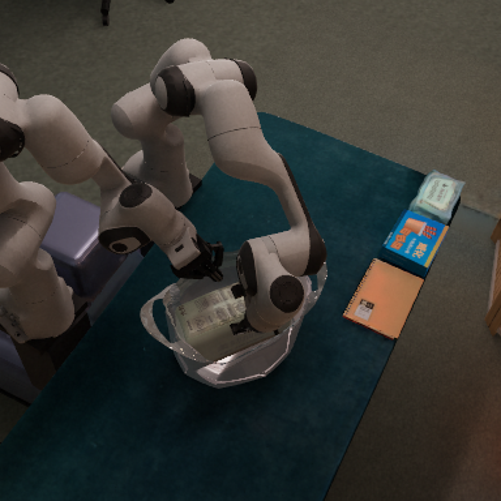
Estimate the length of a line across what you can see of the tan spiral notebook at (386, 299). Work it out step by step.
Actual span ≈ 14.9 cm
Edges: (358, 286), (409, 310)
Span in pixels = sqrt((409 - 358)^2 + (310 - 286)^2) = 56 px
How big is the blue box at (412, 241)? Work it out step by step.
Actual span ≈ 13.9 cm
Edges: (391, 231), (436, 252)
Span in pixels = sqrt((436 - 391)^2 + (252 - 231)^2) = 50 px
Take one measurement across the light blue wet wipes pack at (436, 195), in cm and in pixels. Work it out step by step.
Actual span ≈ 11.4 cm
Edges: (419, 188), (455, 203)
Span in pixels = sqrt((455 - 419)^2 + (203 - 188)^2) = 39 px
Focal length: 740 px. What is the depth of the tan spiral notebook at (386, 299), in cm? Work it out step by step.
Depth = focal length * actual span / span in pixels = 740 * 14.9 / 56 = 196.9 cm
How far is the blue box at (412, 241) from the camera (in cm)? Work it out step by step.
Depth = focal length * actual span / span in pixels = 740 * 13.9 / 50 = 205.7 cm
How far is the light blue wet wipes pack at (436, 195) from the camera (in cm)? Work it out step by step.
Depth = focal length * actual span / span in pixels = 740 * 11.4 / 39 = 216.3 cm
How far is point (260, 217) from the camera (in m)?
2.115
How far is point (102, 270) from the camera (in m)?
2.062
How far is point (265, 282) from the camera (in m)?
1.413
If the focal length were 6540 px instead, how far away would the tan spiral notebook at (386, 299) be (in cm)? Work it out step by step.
Depth = focal length * actual span / span in pixels = 6540 * 14.9 / 56 = 1740.1 cm
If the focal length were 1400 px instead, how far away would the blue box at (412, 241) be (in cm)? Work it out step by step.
Depth = focal length * actual span / span in pixels = 1400 * 13.9 / 50 = 389.2 cm
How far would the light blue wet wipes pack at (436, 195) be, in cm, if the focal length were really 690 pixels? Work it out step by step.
Depth = focal length * actual span / span in pixels = 690 * 11.4 / 39 = 201.7 cm
